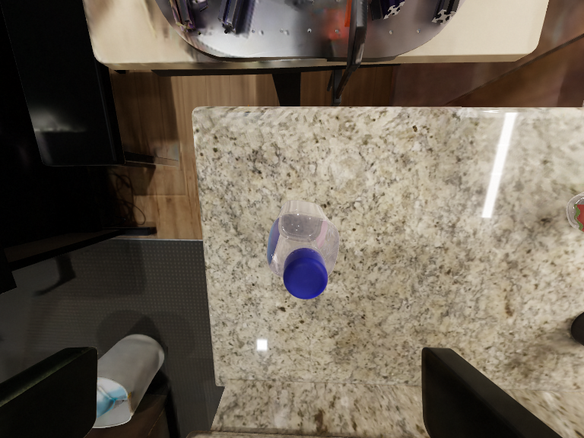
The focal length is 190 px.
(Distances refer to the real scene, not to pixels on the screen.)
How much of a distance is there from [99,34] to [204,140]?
0.244 m

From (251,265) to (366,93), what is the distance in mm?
1129

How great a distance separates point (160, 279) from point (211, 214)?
1.317 metres

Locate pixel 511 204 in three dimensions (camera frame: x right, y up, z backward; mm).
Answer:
(327, 22, -281)

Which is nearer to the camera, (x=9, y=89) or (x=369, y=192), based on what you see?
(x=369, y=192)

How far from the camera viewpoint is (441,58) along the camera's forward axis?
29.3 cm

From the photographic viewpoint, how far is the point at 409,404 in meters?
0.328

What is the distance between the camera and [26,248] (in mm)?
843

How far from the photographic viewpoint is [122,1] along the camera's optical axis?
283 mm

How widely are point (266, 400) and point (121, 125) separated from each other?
147.6cm

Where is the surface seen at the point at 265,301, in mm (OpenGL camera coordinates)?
(-46, -143, -328)

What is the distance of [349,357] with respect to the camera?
34.8 centimetres

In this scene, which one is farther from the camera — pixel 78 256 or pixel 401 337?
pixel 78 256

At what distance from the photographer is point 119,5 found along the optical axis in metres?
0.284

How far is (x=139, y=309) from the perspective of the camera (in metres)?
1.340

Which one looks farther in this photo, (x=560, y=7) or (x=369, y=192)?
(x=560, y=7)

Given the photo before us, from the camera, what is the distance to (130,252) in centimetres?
125.0
